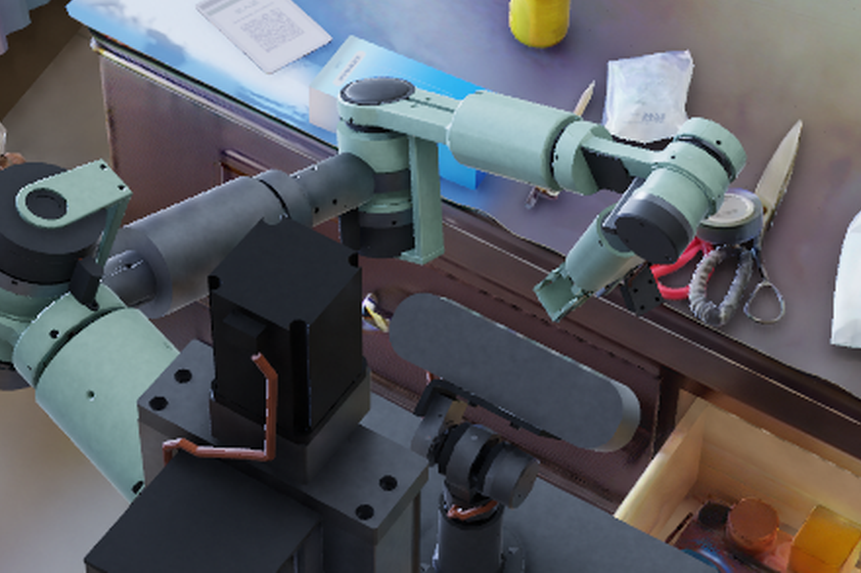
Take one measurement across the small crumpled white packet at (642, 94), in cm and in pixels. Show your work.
True size ≈ 7.6 cm
Endpoints: (606, 91), (686, 98)
Size in the image = √((686 - 606)² + (98 - 91)²) = 80 px
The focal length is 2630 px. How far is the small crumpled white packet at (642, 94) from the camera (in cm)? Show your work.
Distance from the camera = focal length · true size / size in the image = 2630 · 7.6 / 80 = 249.8 cm
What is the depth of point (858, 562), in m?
2.549
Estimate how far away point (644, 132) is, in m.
2.471
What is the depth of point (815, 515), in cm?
251.3
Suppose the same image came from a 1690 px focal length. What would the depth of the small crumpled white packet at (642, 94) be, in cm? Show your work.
Distance from the camera = focal length · true size / size in the image = 1690 · 7.6 / 80 = 160.6 cm
